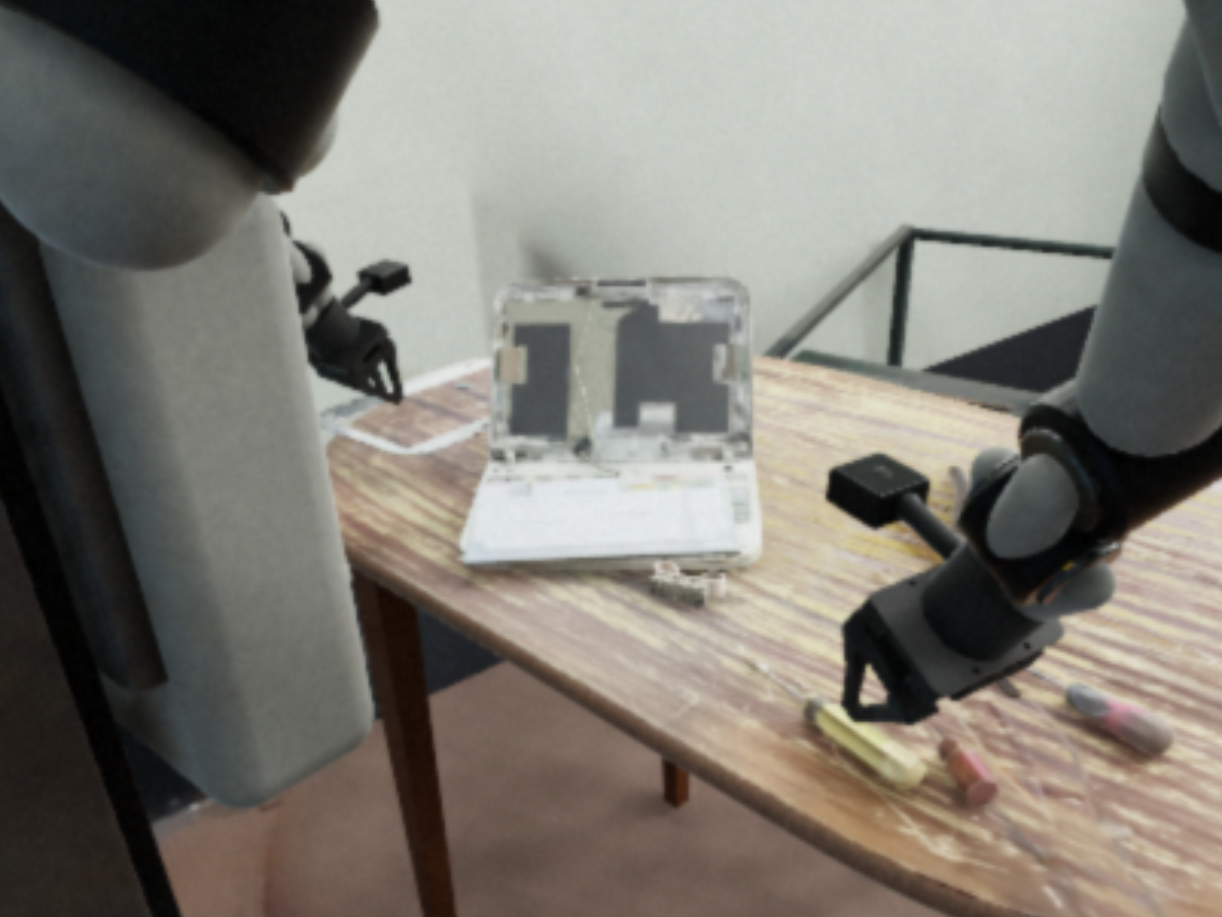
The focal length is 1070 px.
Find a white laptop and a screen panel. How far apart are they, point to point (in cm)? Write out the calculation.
White laptop: pixel (687, 370), depth ~ 106.1 cm
Screen panel: pixel (626, 507), depth ~ 96.6 cm
Difference in the image plane ~ 15.6 cm
Depth difference = 106.1 - 96.6 = 9.5 cm
Total distance = sqrt(difference in the image plane**2 + depth difference**2) = sqrt(15.6**2 + 9.5**2) = 18.3 cm
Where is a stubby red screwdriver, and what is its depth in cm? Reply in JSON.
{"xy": [982, 793], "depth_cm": 63.7}
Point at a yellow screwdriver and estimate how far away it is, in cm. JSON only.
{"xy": [900, 763], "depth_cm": 64.9}
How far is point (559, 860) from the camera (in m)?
1.652
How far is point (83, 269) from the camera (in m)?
0.380
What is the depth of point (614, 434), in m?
1.061
